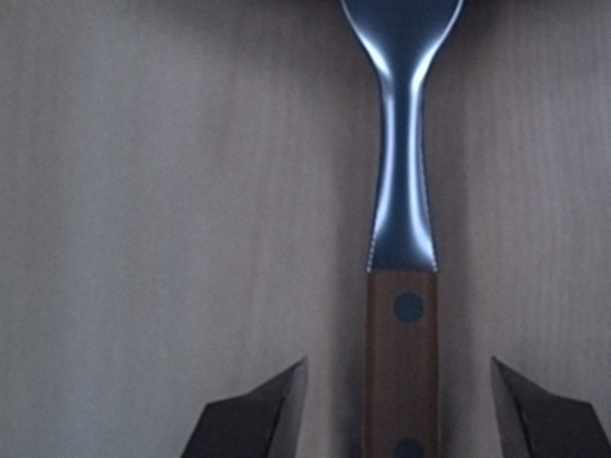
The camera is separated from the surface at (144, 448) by 18.3 cm.
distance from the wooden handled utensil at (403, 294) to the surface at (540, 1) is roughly 8.6 cm
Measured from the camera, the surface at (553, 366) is 17.6 cm away.
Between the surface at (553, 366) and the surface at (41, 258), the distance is 11.6 cm.
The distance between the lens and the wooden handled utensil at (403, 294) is 15.6 cm.
